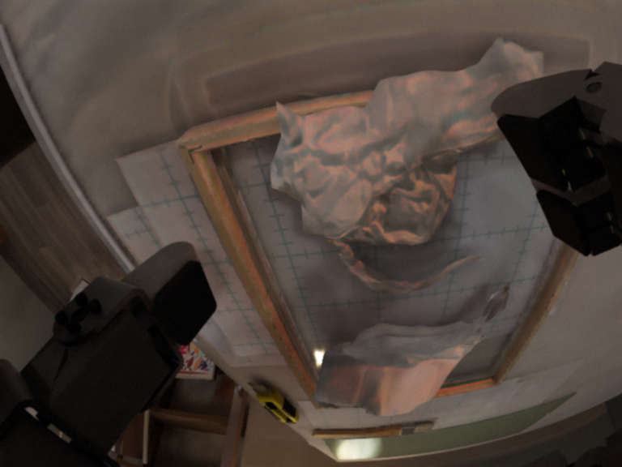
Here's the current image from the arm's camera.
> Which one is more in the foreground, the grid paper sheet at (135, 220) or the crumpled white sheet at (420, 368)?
the grid paper sheet
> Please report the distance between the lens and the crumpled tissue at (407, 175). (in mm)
roughly 121 millimetres
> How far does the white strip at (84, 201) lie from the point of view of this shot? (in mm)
roughly 160 millimetres
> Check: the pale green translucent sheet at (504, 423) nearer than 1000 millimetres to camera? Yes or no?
yes
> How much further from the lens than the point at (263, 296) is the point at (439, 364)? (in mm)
roughly 47 millimetres
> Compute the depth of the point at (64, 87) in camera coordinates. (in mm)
roughly 115 millimetres
